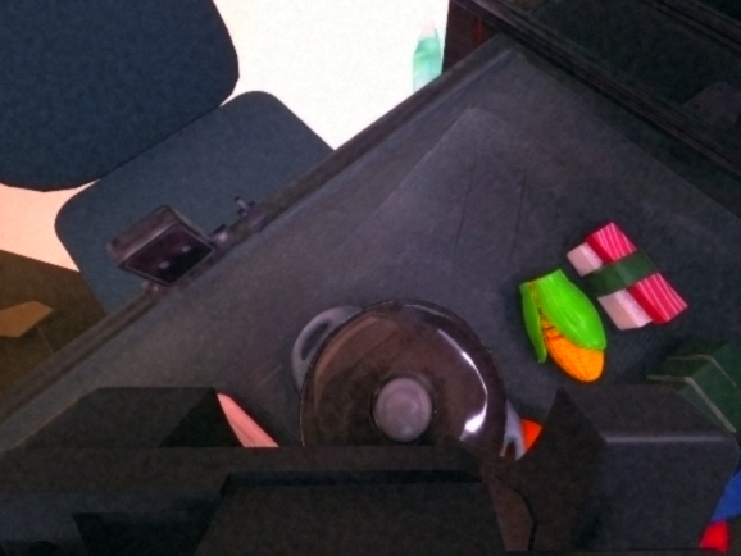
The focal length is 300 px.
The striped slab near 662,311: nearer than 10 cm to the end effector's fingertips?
no
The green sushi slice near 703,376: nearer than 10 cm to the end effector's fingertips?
no
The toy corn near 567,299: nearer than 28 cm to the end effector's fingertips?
yes
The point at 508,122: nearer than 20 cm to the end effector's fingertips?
no
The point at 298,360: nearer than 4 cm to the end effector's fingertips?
no
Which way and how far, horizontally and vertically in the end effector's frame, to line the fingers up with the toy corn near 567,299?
right by 11.7 cm, up by 3.5 cm
